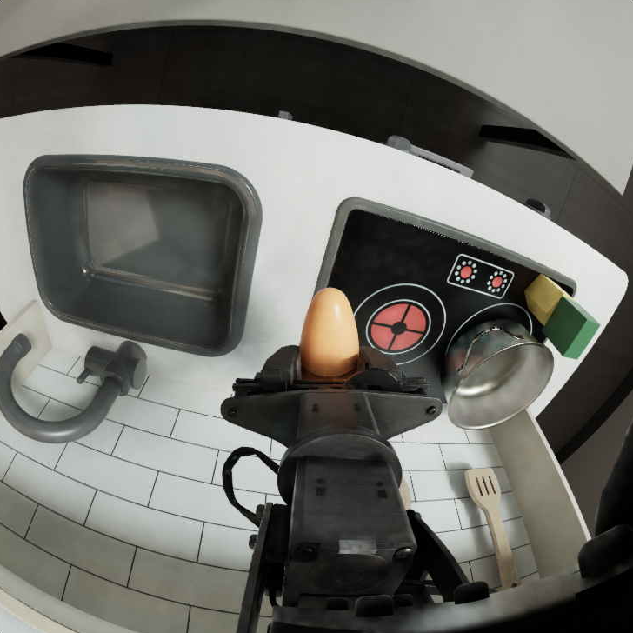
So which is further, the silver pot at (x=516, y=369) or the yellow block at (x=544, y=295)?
The silver pot is further.
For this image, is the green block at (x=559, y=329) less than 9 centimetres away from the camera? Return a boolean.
false
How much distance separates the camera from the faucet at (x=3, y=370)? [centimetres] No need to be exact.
Somewhere near 17 centimetres.
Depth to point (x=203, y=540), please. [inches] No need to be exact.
Its depth is about 7 inches.
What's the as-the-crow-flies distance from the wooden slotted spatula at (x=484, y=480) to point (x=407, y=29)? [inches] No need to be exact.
It comes to 19 inches.
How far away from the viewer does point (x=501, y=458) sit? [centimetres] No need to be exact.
Roughly 32 centimetres.
